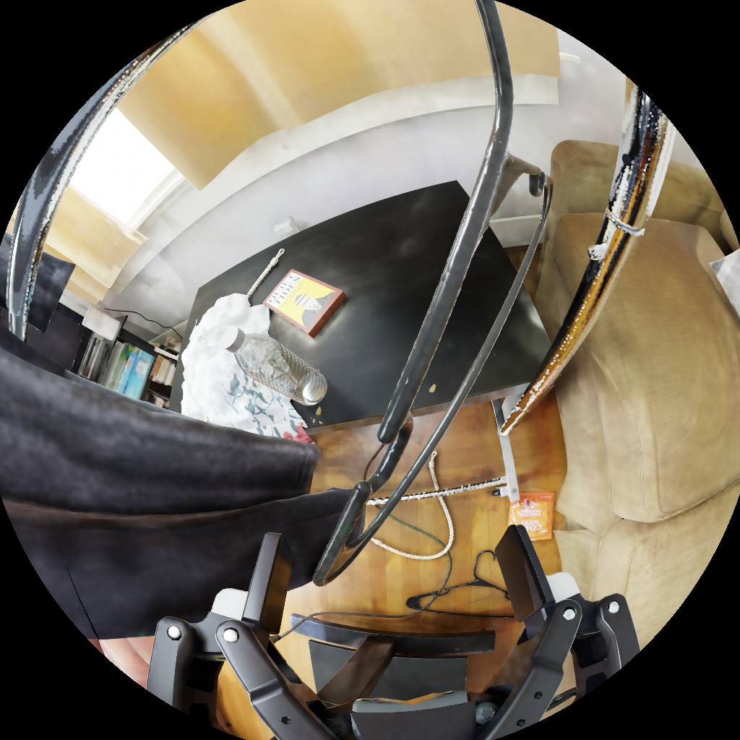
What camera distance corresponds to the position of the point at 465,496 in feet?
2.260

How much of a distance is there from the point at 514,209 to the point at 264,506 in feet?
3.672

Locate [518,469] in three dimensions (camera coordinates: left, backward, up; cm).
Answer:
(-43.1, -66.3, -28.9)

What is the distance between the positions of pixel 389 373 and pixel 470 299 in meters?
0.184

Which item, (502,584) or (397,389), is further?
(502,584)

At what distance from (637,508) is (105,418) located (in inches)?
21.96

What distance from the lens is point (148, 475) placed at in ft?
0.305

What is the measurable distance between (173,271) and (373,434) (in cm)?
117.4

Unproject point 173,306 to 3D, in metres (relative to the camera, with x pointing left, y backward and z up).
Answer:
(1.126, -1.222, 0.362)

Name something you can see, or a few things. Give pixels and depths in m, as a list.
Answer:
- water bottle [272, 359]: 0.314 m
- black hanger [495, 164]: 0.062 m
- yellow book [311, 302]: 0.510 m

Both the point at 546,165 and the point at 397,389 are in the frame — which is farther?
the point at 546,165

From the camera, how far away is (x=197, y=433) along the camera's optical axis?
0.123 m

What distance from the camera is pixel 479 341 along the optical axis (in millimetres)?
385

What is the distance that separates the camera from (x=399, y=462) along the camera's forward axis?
2.613 feet

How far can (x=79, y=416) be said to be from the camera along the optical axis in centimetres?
6.3

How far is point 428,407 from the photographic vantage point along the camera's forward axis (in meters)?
0.386

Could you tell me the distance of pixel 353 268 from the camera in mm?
537

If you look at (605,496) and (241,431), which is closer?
(241,431)
